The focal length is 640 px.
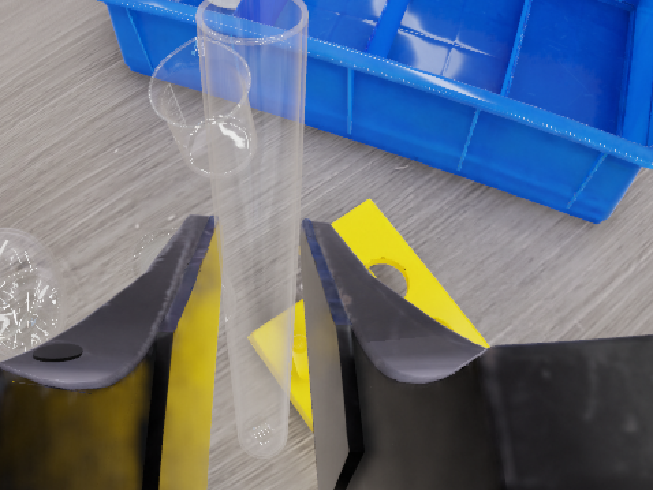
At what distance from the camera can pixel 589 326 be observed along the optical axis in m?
0.35

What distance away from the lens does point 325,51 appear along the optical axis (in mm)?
317

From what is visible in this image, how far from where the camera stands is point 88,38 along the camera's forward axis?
0.44m

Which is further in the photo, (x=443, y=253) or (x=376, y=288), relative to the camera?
(x=443, y=253)

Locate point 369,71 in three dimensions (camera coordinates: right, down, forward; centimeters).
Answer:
(2.2, -8.7, 31.3)

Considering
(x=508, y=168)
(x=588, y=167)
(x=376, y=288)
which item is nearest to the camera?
(x=376, y=288)

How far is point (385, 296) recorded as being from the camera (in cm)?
10.1

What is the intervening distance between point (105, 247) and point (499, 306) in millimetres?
236

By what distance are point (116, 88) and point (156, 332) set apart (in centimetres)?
37.6

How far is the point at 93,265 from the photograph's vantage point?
14.58 inches

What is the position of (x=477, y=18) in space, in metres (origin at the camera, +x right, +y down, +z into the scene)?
(0.109, -0.157, 0.424)

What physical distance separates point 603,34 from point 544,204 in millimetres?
150

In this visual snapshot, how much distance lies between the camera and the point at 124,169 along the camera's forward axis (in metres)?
0.39

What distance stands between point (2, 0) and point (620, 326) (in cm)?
52.0

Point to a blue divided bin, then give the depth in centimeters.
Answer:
[578,29], 42.1 centimeters

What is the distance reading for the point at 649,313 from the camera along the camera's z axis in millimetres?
351

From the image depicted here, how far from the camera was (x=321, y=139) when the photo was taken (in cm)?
39.8

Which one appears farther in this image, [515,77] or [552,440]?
[515,77]
